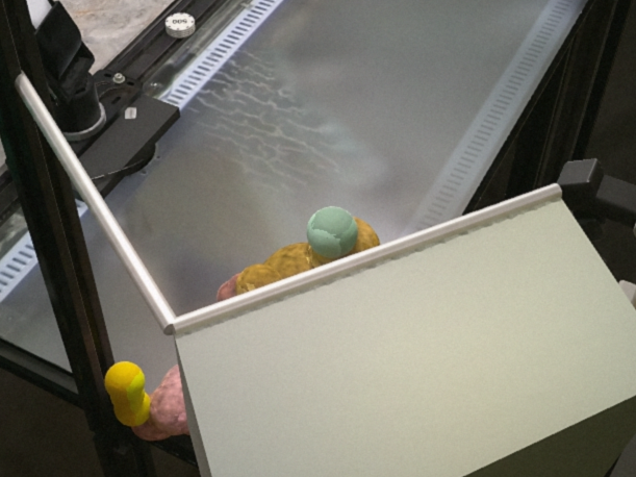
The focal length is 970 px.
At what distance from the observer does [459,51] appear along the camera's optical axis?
51.91 inches

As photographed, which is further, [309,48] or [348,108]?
[309,48]

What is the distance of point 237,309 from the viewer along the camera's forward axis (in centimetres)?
51.1

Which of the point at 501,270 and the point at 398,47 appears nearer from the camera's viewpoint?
the point at 501,270

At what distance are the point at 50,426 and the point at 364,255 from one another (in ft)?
4.577

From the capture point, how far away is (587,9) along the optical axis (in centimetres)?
147.0

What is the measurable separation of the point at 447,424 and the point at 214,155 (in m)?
0.749

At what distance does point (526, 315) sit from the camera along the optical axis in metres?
0.529

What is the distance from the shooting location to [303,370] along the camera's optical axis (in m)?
0.490

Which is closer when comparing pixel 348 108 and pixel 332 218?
pixel 332 218

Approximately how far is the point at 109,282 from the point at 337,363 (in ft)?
1.943

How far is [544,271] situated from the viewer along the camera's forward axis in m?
0.553

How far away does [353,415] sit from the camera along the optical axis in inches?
18.69

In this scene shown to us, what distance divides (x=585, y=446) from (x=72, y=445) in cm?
141.9

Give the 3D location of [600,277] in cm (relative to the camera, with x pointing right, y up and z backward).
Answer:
(16.0, -2.2, -55.4)

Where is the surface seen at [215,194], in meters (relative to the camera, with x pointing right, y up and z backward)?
(-0.120, 0.052, -1.131)

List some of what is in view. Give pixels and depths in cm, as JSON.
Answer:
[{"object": "pink plush toy", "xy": [163, 422], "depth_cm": 84.9}]

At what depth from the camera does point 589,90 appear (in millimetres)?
1880
